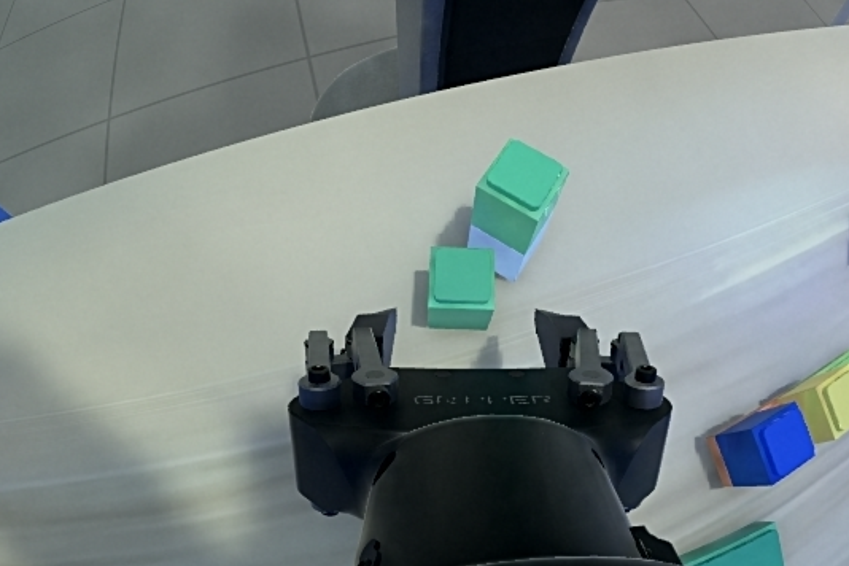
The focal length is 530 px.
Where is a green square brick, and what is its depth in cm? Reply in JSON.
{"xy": [460, 285], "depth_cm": 24.6}
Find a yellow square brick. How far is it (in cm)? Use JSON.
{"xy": [830, 391], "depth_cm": 20.4}
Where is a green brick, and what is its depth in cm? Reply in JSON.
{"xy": [527, 189], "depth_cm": 22.4}
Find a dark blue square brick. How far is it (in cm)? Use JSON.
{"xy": [757, 447], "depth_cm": 20.0}
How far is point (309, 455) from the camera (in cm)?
11.0
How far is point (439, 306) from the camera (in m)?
0.247
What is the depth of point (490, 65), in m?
0.593
